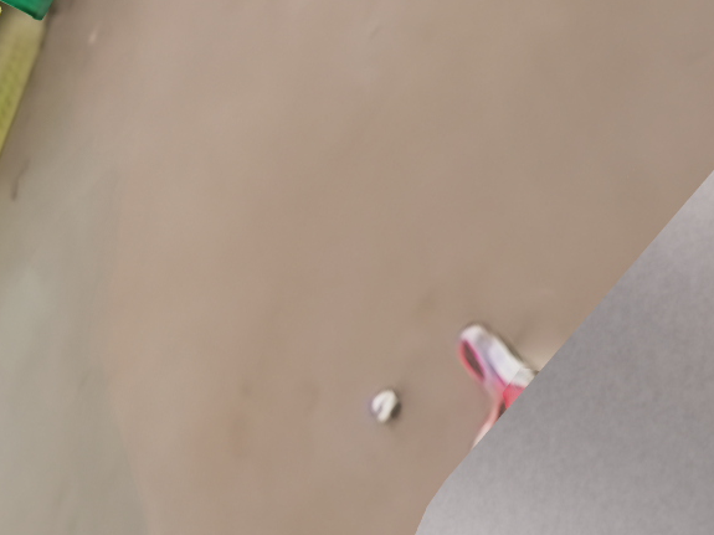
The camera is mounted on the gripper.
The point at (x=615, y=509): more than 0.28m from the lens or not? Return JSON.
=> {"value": true}
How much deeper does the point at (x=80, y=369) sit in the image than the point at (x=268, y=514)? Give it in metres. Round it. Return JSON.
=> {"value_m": 0.4}
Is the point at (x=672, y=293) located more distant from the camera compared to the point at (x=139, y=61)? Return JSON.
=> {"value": false}
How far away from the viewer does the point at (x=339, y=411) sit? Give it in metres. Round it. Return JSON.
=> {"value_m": 1.4}
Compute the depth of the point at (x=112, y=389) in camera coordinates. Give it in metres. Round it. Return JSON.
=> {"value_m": 1.8}
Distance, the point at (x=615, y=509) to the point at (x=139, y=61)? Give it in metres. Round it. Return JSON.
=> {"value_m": 1.5}
